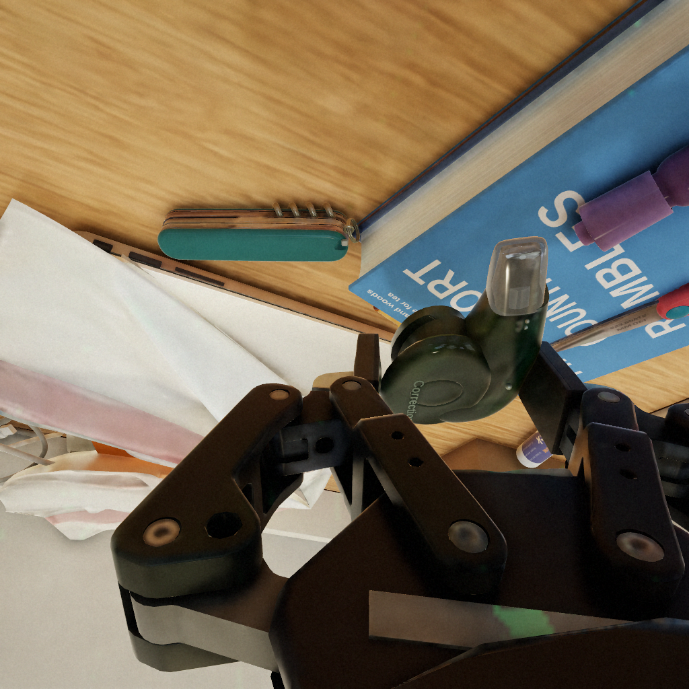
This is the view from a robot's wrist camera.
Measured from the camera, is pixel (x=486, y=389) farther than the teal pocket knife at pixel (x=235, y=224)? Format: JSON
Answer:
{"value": false}
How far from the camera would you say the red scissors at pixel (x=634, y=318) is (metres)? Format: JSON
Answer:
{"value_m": 0.217}
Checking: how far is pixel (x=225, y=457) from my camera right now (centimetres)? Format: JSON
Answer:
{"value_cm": 9.5}
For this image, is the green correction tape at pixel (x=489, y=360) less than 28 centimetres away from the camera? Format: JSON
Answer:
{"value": true}
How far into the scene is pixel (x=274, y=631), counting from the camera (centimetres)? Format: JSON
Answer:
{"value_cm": 6.8}
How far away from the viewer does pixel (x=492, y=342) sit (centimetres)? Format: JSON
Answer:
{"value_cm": 13.8}
